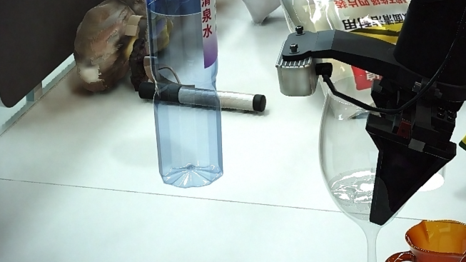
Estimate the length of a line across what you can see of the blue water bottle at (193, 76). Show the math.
Actual size: about 5.8 cm
Opposite edges: (154, 79), (216, 75)
Apparent size = sqrt((216 - 154)^2 + (79 - 75)^2) = 62 px
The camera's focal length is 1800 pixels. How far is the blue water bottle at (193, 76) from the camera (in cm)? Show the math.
Distance = focal length * actual size / apparent size = 1800 * 5.8 / 62 = 168.4 cm
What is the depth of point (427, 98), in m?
1.181
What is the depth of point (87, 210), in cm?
165.9
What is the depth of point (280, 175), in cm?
171.5
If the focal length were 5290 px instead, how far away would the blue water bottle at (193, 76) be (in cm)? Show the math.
Distance = focal length * actual size / apparent size = 5290 * 5.8 / 62 = 494.9 cm
